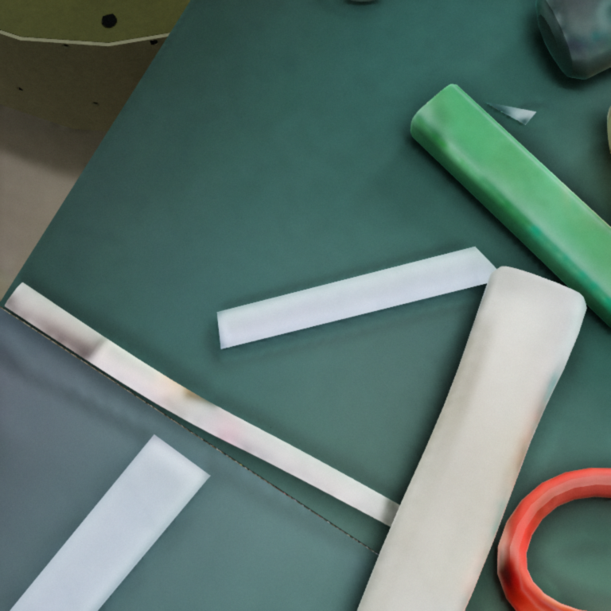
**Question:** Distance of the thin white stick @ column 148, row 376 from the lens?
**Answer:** 375 millimetres

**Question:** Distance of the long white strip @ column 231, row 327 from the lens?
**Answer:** 379 millimetres

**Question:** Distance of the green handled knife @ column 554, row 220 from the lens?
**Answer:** 369 millimetres

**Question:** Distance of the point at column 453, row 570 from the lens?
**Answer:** 333 millimetres

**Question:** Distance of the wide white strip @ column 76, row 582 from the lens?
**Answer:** 357 millimetres

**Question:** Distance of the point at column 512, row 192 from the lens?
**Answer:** 373 millimetres

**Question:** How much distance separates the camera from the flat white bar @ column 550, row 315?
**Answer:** 354 millimetres

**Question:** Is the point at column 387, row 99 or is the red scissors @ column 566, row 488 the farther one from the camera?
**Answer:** the point at column 387, row 99

